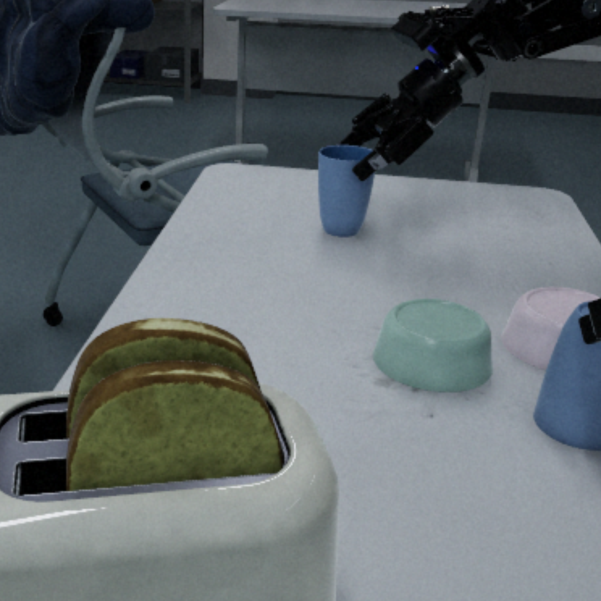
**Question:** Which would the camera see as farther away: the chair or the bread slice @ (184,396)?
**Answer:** The chair

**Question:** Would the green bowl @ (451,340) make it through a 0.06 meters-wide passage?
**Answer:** No

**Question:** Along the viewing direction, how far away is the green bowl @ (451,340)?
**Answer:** 0.757 meters

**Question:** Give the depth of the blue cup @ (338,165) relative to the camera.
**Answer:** 1.053 meters

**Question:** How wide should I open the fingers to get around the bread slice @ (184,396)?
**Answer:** 0.059 meters

